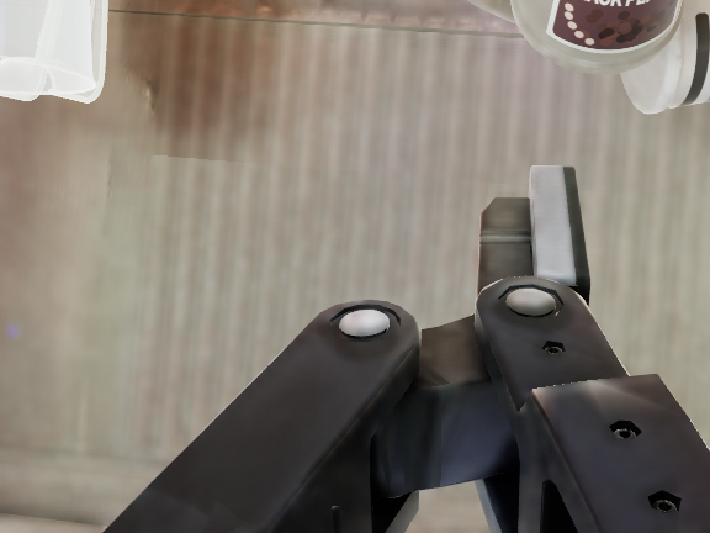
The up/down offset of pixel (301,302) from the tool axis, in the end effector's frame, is 141 mm down.
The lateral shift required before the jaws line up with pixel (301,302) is 103 mm left.
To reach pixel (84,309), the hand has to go left.
